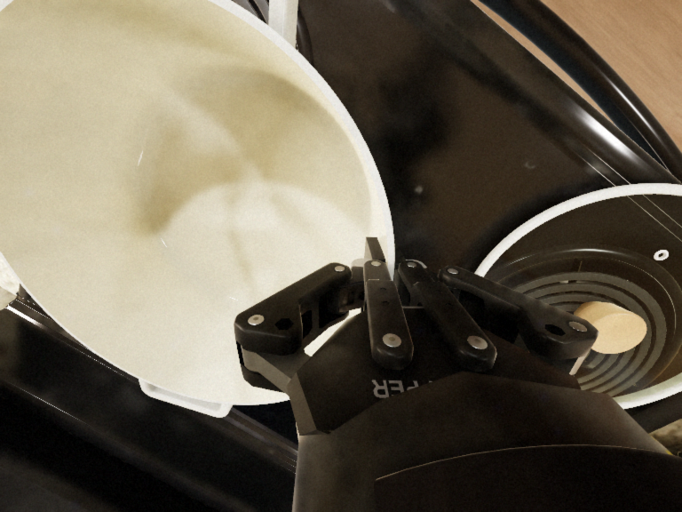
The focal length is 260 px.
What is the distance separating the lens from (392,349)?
7.3 cm

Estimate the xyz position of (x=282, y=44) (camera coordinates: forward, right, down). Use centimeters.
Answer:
(9.9, -2.2, -8.0)

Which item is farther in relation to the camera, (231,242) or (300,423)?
(231,242)

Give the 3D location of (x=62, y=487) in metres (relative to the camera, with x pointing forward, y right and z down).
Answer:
(0.271, -0.288, 0.239)

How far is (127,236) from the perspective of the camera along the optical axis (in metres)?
0.236

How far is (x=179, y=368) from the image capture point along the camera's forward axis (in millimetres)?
216

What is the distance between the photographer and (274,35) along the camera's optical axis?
0.098 m

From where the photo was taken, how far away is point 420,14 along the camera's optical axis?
0.195m

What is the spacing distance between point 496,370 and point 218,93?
0.813 ft

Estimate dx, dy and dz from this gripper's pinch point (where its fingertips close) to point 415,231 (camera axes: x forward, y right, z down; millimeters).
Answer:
(86, 49, -21)

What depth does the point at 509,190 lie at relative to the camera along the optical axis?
235 mm

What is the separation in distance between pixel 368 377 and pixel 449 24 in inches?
9.70

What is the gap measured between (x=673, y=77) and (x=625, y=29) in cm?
23.1

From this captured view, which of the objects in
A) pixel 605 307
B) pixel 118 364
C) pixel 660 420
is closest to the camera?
pixel 118 364

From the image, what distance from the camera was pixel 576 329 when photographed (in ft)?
0.296

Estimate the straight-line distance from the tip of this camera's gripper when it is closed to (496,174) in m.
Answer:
0.144

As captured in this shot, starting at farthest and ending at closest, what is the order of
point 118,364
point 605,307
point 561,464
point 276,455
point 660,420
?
point 276,455 → point 660,420 → point 605,307 → point 118,364 → point 561,464

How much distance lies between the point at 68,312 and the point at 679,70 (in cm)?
159.4

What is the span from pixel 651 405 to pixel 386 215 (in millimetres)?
422

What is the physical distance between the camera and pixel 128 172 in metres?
0.227

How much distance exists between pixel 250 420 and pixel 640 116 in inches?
23.79

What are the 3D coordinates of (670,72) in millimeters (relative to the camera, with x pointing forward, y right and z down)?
(855, 1079, -600)

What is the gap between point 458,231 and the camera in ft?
0.838

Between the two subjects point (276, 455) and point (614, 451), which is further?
point (276, 455)

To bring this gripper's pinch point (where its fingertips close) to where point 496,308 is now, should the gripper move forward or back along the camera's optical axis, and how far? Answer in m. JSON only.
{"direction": "back", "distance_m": 0.066}

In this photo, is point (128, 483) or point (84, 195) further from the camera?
point (128, 483)

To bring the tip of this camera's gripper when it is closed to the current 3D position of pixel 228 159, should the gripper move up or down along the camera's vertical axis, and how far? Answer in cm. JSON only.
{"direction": "up", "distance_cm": 8.0}
